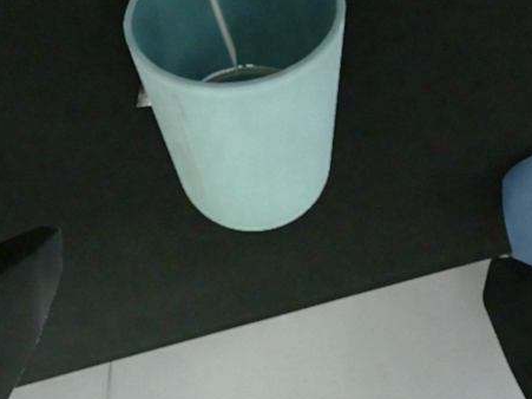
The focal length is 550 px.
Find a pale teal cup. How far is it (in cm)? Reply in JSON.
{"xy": [270, 13], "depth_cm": 21.7}
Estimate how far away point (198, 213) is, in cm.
34.3
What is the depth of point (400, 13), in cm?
22.8
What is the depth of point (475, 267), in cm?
42.3
